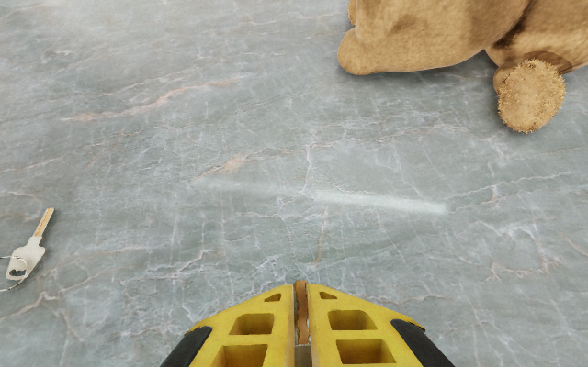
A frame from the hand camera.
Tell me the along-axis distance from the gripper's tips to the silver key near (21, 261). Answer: Looks like 6.3 cm.
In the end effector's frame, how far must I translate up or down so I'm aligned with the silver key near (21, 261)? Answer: The gripper should go 3.7 cm down.
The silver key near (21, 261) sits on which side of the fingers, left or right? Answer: The answer is left.
